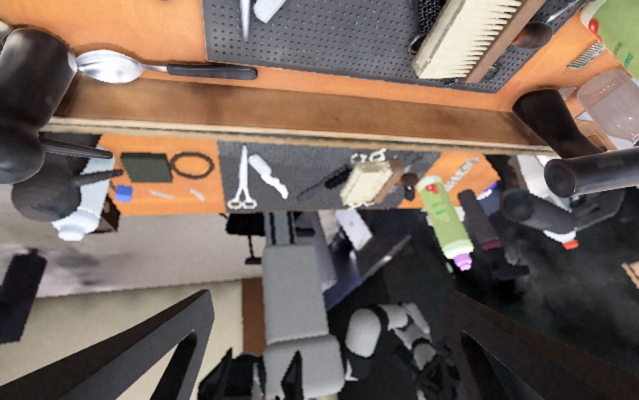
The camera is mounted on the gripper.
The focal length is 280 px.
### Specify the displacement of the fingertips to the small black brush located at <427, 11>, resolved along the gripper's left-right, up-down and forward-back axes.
right 103 mm, up 149 mm, forward 251 mm

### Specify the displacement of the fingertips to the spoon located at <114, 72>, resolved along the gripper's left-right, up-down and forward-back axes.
left 236 mm, up 93 mm, forward 254 mm

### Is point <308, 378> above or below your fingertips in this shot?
below

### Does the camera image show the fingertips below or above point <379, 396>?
above

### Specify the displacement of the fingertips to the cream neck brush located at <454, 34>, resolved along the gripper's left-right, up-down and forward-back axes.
right 129 mm, up 126 mm, forward 238 mm

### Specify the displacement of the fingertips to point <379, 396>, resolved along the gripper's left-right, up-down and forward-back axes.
right 46 mm, down 161 mm, forward 71 mm

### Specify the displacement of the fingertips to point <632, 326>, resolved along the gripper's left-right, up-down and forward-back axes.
right 363 mm, down 183 mm, forward 171 mm

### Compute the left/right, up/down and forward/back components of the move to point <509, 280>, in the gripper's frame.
right 213 mm, down 129 mm, forward 183 mm

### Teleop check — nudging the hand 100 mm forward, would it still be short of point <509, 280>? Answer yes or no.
yes

